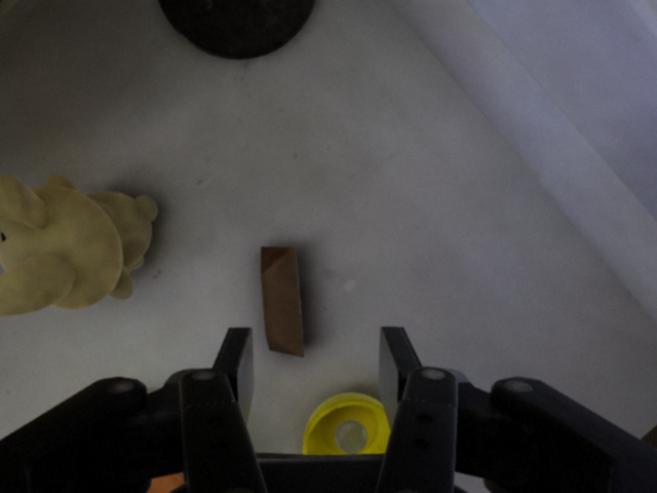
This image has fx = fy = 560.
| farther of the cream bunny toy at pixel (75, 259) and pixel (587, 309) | pixel (587, 309) |
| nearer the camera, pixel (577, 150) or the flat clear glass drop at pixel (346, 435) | pixel (577, 150) |
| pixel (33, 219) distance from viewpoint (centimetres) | 22.2 |
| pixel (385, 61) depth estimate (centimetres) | 33.2 |
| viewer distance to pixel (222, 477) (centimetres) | 8.8 |
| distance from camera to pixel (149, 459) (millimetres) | 126 |
